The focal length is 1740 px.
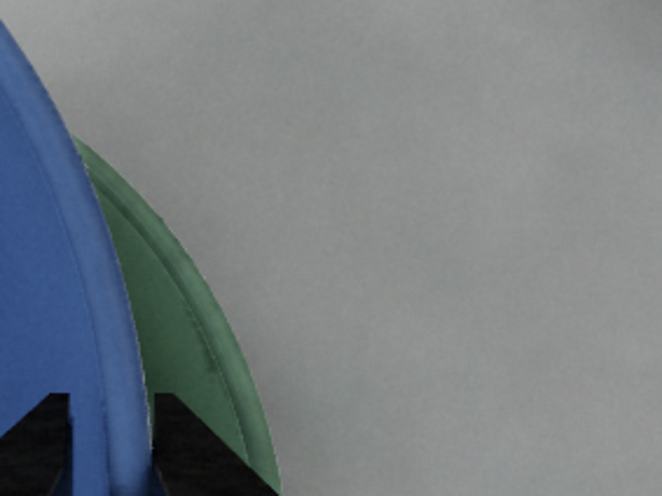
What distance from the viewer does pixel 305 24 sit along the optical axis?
0.265 meters

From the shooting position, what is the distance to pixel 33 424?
5.02 inches

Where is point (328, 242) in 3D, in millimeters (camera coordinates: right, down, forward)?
(0, -1, 257)

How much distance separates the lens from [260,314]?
0.255 m

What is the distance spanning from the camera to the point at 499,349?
252 millimetres

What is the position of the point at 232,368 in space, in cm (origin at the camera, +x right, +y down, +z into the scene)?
(-1.1, 1.3, 18.9)

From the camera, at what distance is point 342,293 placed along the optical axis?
255 millimetres

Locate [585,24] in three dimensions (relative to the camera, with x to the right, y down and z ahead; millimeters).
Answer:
(38, -33, 262)

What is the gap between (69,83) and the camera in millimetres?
265

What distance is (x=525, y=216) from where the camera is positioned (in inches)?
10.09

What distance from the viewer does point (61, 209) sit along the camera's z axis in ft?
0.413

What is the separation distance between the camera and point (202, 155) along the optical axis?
26.1cm
